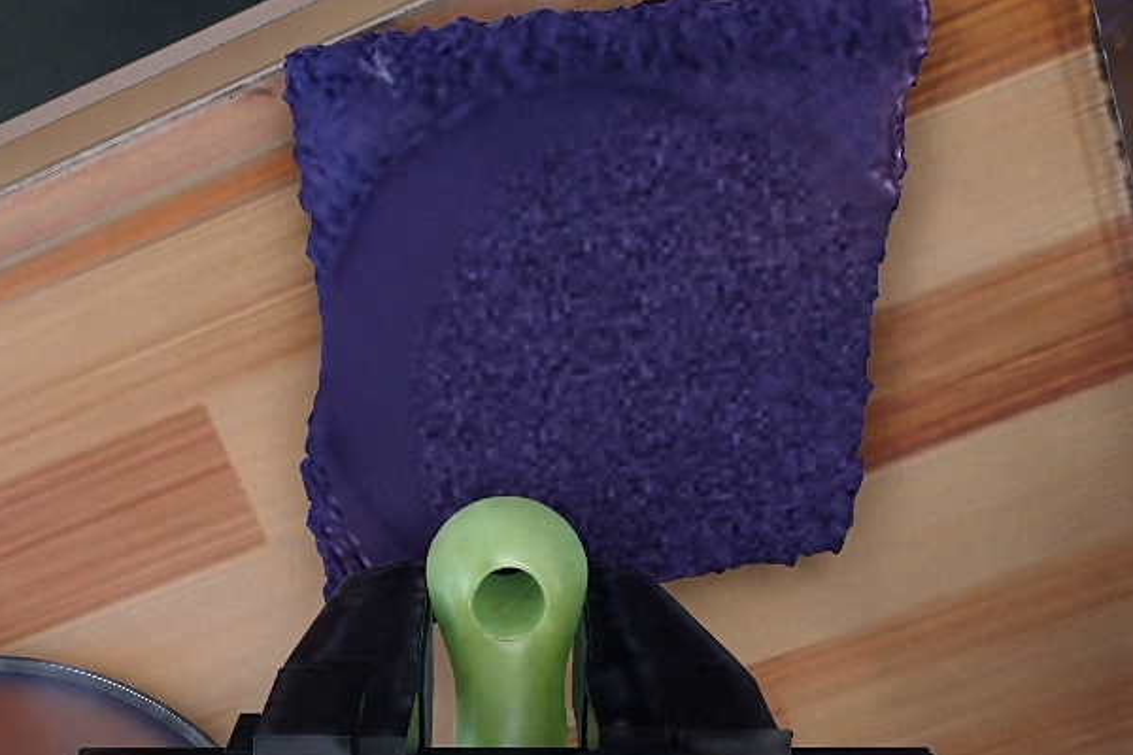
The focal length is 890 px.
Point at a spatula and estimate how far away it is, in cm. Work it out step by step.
Location: (514, 674)
Endpoints: (436, 621), (577, 621)
Apparent size = 577 - 436 = 141 px
Actual size ~ 2.0 cm
Distance from the camera = focal length * actual size / apparent size = 890 * 2.0 / 141 = 12.6 cm
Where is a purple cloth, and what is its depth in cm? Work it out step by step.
Location: (501, 223)
Endpoints: (317, 304), (878, 270)
Apparent size = sqrt((878 - 317)**2 + (304 - 270)**2) = 562 px
Actual size ~ 9.4 cm
Distance from the camera = focal length * actual size / apparent size = 890 * 9.4 / 562 = 14.9 cm
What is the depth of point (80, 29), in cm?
64.4
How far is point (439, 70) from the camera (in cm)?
13.9
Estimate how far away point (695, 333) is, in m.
0.151
